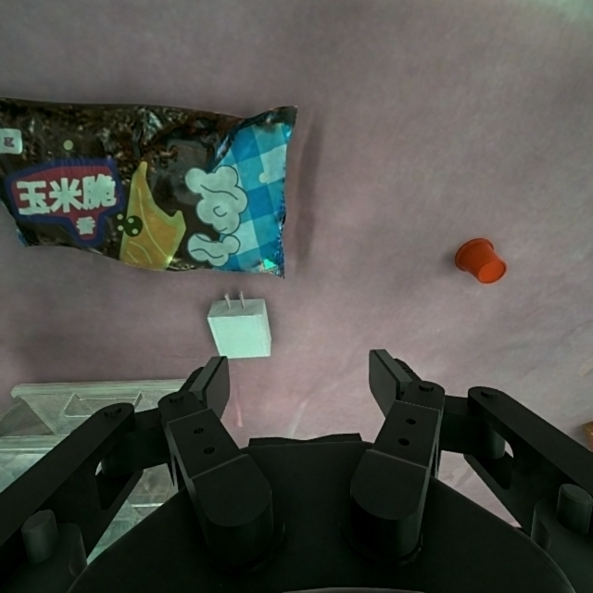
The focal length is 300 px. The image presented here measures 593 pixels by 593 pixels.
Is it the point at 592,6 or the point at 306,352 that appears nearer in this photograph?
the point at 592,6

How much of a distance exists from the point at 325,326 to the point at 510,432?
0.708 ft

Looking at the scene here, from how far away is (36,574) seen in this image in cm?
5.6

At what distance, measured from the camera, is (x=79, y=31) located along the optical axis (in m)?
0.16

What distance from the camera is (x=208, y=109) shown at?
18.6cm

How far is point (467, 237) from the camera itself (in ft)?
0.79

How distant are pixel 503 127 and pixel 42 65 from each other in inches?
11.21

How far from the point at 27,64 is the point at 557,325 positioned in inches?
18.43

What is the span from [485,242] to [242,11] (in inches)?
8.96

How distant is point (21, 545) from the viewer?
58mm

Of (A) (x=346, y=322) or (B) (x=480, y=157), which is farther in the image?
(A) (x=346, y=322)

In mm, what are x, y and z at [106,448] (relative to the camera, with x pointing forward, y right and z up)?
(83, -53, -42)

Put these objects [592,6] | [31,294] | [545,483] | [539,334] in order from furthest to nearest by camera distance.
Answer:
[539,334], [31,294], [592,6], [545,483]

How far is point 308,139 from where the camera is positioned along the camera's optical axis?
0.647 feet

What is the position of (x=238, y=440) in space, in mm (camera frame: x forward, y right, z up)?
(414, -80, -200)

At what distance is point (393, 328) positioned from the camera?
0.978 feet

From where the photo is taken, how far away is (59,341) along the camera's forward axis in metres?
0.30
